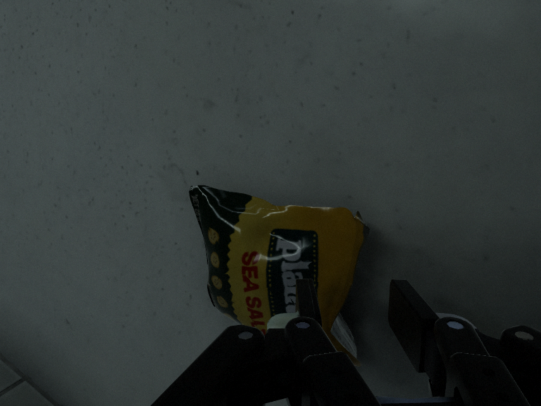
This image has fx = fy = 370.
**Which sits closer to the camera, the spot at (372, 335) or the spot at (530, 84), in this frame?**
the spot at (530, 84)

**Which sits closer to the camera, the spot at (225, 153) or the spot at (449, 219), in this frame?**
the spot at (449, 219)

**Which sits closer to the camera, the spot at (180, 353) or the spot at (406, 341), in this frame?**
the spot at (406, 341)

**So is the spot at (160, 106) further from the camera than 120 millimetres, would you say? Return a boolean.**
true

**How far do you reckon the spot at (449, 219) is from the spot at (225, 153)?**
161 millimetres

